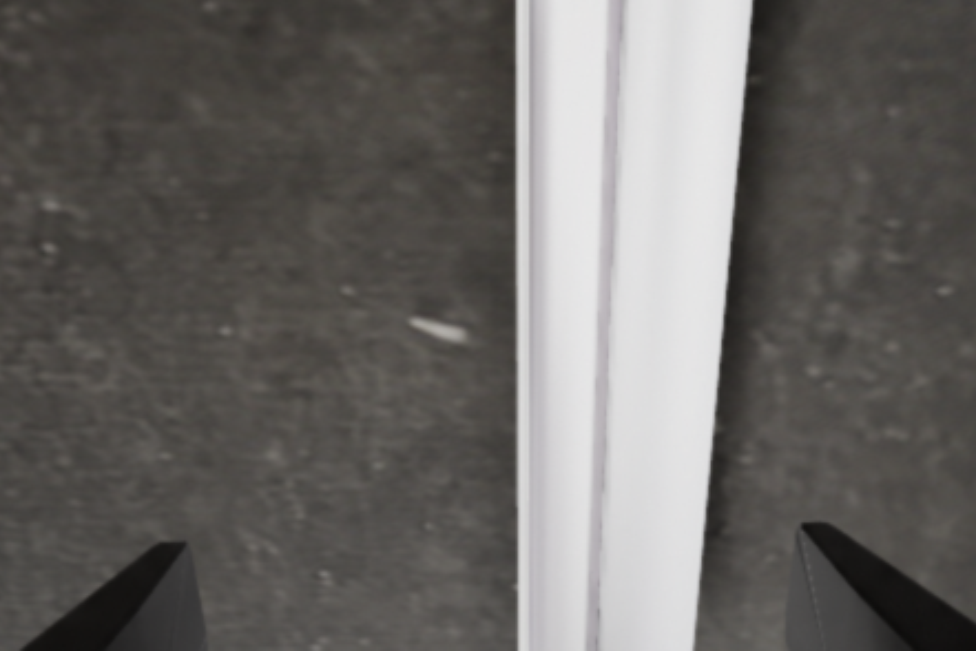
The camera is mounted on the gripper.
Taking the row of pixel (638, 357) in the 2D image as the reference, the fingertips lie below it.
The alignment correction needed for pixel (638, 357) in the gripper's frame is 3.0 cm to the right and 4.1 cm down.
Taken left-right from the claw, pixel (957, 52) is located 10.9 cm to the right.
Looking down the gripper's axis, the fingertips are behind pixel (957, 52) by 17.3 cm.
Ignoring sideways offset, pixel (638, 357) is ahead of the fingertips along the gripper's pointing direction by 10.7 cm.
